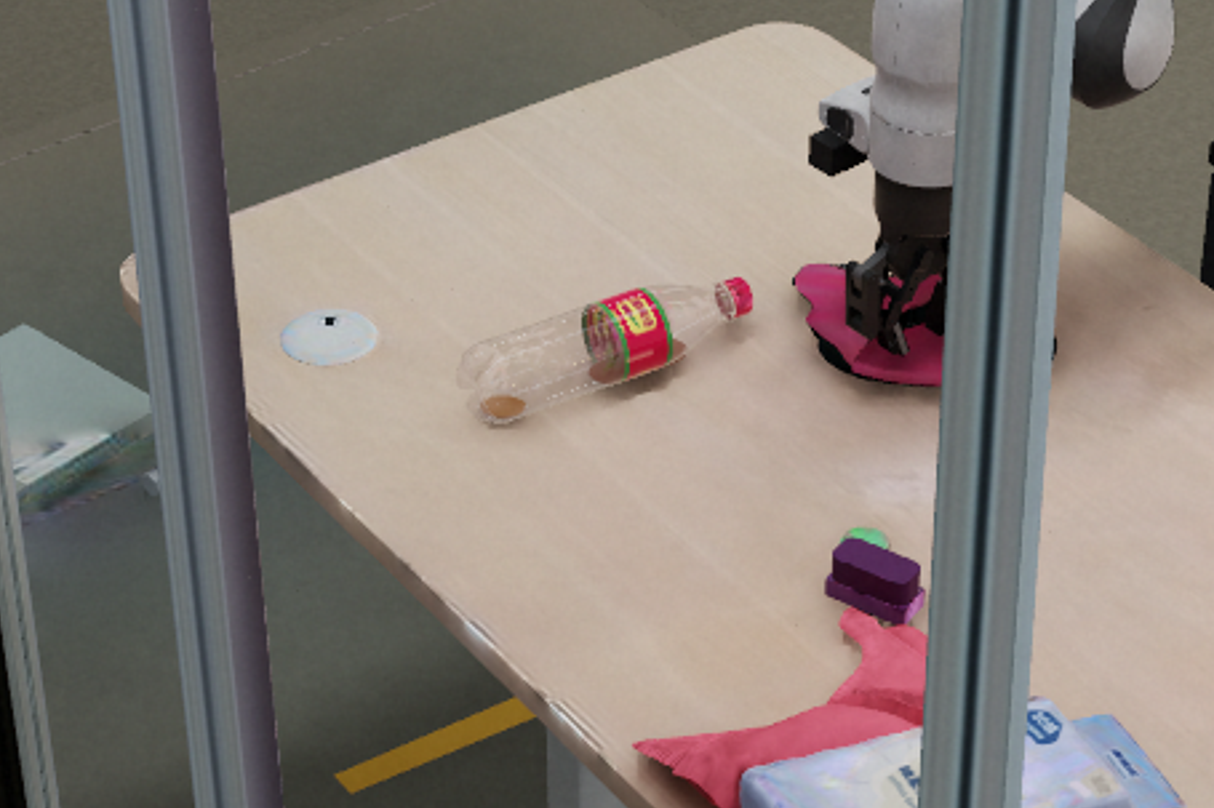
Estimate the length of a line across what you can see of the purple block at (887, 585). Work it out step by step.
Actual size ≈ 6.7 cm
Opposite edges: (833, 562), (922, 600)
Apparent size = √((922 - 833)² + (600 - 562)²) = 97 px
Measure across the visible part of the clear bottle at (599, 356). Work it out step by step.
Actual size ≈ 6.4 cm
Opposite edges: (583, 307), (610, 386)
Apparent size = √((610 - 583)² + (386 - 307)²) = 83 px
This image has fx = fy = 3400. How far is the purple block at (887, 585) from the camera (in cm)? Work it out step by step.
Depth = focal length · actual size / apparent size = 3400 · 6.7 / 97 = 234.8 cm
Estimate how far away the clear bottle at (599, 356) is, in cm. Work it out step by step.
Depth = focal length · actual size / apparent size = 3400 · 6.4 / 83 = 262.2 cm
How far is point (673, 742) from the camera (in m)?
2.231
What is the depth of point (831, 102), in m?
2.508
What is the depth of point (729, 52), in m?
2.998
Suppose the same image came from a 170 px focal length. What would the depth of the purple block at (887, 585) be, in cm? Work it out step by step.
Depth = focal length · actual size / apparent size = 170 · 6.7 / 97 = 11.7 cm
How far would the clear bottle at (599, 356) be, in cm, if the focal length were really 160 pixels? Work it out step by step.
Depth = focal length · actual size / apparent size = 160 · 6.4 / 83 = 12.3 cm
